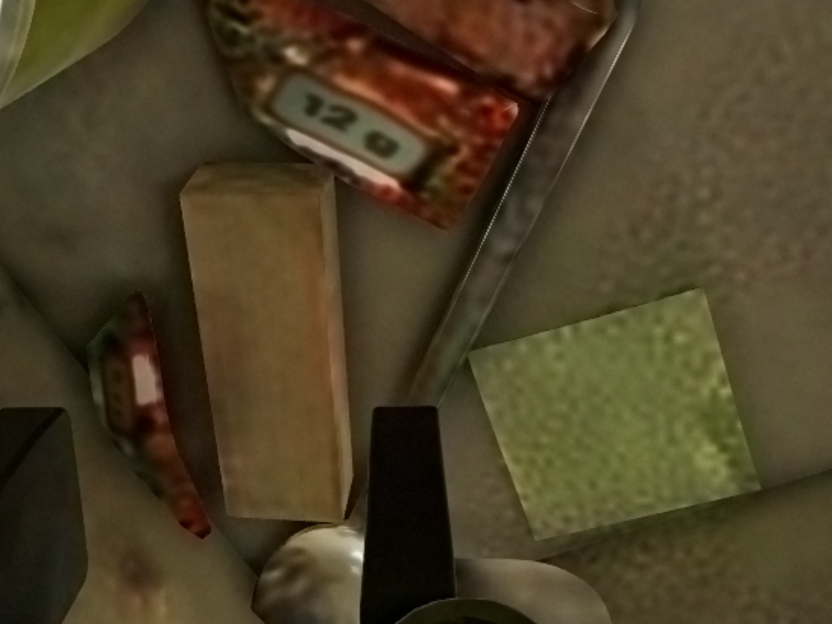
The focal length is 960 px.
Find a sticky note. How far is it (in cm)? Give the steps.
Position in the image: (560, 413)
Endpoints: (501, 451), (730, 388)
Span in pixels = √((730 − 501)² + (451 − 388)²) = 238 px
True span ≈ 4.8 cm
Distance = focal length × true span / span in pixels = 960 × 4.8 / 238 = 19.4 cm
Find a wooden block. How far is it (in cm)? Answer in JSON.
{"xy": [242, 214], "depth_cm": 16.4}
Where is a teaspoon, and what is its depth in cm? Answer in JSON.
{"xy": [589, 78], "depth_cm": 15.8}
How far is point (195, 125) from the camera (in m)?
0.173
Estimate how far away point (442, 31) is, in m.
0.157
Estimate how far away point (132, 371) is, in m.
0.192
